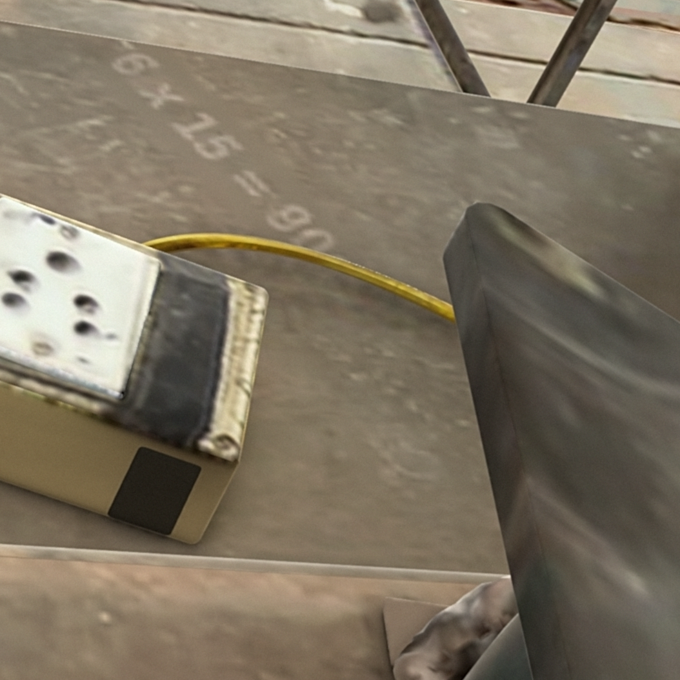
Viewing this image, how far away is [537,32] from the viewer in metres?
1.17

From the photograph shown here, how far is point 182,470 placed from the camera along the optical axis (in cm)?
65.9

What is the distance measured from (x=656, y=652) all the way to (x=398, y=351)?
47.8 centimetres

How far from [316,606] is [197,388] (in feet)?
0.26

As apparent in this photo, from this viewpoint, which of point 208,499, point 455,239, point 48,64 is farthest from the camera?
point 48,64

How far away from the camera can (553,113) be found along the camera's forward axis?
885mm

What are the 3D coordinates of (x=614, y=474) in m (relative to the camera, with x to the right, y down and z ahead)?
(0.034, 0.017, 0.308)

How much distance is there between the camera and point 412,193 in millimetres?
824

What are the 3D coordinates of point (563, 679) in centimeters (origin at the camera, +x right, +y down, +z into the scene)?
(2.6, 3.9, 28.4)

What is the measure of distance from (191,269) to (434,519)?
10.2 centimetres

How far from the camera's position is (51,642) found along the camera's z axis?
58.4cm

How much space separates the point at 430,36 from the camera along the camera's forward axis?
1.14 meters

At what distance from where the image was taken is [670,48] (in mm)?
1199

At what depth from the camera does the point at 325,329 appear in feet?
2.50

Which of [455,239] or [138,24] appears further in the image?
[138,24]

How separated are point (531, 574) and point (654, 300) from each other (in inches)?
21.32

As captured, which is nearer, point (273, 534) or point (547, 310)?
point (547, 310)
